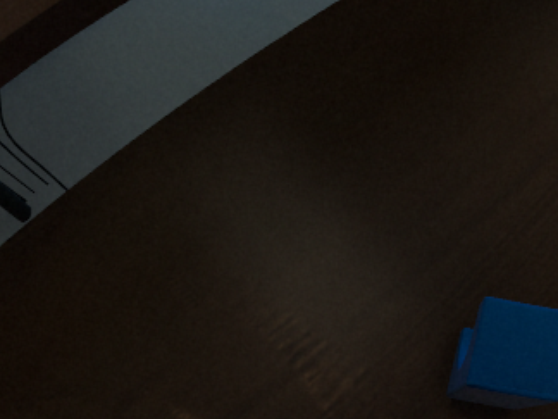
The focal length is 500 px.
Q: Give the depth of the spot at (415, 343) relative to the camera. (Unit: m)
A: roughly 0.202 meters
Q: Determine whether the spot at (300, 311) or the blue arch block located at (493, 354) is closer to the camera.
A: the blue arch block located at (493, 354)
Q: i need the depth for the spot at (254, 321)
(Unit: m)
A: roughly 0.221 meters
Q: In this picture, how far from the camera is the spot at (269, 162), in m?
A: roughly 0.253 meters
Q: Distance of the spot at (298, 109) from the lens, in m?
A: roughly 0.264 meters
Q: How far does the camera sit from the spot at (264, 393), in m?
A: roughly 0.207 meters
